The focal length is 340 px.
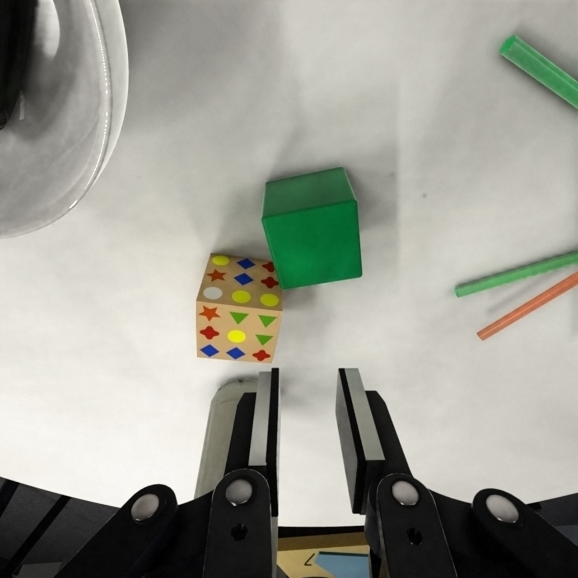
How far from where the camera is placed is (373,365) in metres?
0.331

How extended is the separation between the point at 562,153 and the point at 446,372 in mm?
215

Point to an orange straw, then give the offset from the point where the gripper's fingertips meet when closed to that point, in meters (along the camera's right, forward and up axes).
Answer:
(531, 306), offset (0.170, 0.128, 0.023)

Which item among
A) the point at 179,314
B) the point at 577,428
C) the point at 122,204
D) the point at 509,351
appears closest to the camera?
the point at 122,204

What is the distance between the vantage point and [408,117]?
0.189 m

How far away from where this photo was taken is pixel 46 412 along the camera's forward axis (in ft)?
1.235

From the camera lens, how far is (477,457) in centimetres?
46.4

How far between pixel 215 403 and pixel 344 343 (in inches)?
5.35

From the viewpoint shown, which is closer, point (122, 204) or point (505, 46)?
point (505, 46)

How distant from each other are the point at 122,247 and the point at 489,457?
525 mm

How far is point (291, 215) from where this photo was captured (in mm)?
172

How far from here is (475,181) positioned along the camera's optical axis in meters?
0.213

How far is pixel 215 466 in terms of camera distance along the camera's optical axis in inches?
10.70

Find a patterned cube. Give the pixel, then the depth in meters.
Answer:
[249,295], 0.215 meters

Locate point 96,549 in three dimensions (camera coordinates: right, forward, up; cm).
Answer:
(-3.6, 6.2, -4.8)

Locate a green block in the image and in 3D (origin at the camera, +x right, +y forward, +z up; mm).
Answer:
(330, 247), at (23, 184, 23)

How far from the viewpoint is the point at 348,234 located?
0.179 m

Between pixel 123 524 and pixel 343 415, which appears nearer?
pixel 123 524

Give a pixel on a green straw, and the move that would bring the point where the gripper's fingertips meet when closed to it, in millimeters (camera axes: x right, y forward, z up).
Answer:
(487, 284), offset (144, 139, 39)

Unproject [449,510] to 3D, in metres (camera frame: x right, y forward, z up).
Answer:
(0.036, 0.075, -0.049)

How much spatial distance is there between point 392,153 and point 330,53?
0.211 ft
